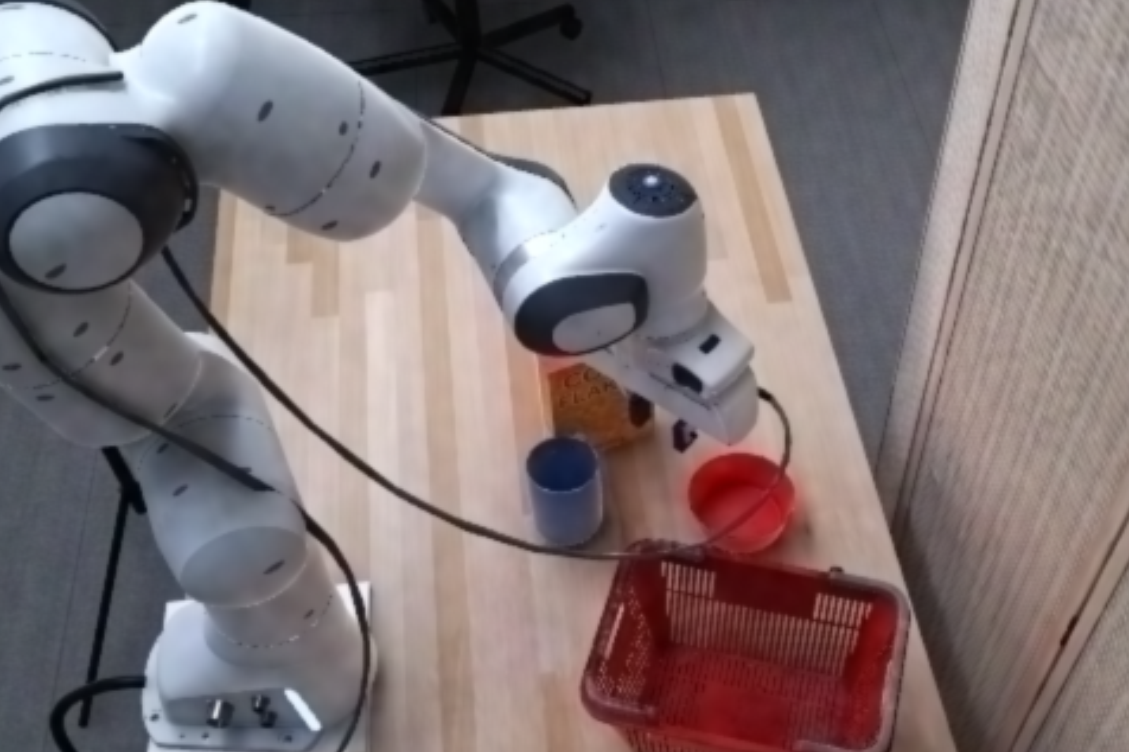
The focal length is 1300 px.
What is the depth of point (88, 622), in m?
2.243
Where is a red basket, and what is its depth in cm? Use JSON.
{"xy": [750, 746], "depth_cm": 114.7}
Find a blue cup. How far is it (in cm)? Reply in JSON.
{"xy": [568, 499], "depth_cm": 136.2}
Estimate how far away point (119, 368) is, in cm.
87.0
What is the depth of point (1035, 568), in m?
1.303
